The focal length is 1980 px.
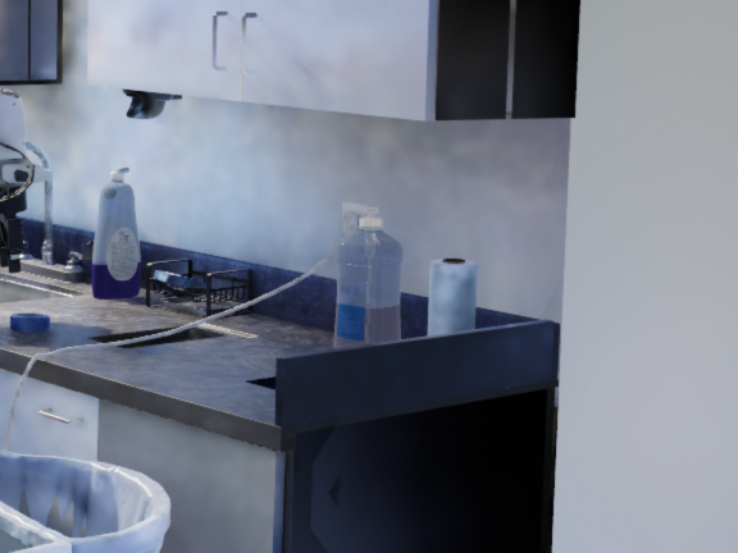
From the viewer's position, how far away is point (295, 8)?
3315mm

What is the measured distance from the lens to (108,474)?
3.197 meters

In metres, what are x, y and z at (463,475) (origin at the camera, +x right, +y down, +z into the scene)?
(0.157, 0.332, 3.299)

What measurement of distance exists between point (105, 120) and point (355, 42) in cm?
125.2

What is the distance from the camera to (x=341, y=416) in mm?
3062

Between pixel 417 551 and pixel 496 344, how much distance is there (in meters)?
0.364

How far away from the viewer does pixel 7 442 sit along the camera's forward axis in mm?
3426

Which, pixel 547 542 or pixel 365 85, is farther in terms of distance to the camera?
pixel 547 542

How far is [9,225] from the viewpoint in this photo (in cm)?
372.0

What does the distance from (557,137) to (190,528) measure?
2.962 ft

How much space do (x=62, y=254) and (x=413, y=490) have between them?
1.517 meters

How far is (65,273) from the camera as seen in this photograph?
4.293m

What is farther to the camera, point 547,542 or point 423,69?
point 547,542

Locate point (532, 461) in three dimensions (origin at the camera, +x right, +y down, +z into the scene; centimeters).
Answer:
(28.2, 32.0, 341.3)

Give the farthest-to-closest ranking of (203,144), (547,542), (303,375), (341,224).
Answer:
1. (203,144)
2. (341,224)
3. (547,542)
4. (303,375)

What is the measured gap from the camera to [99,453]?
3.357 meters

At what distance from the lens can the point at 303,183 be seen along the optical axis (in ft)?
12.678
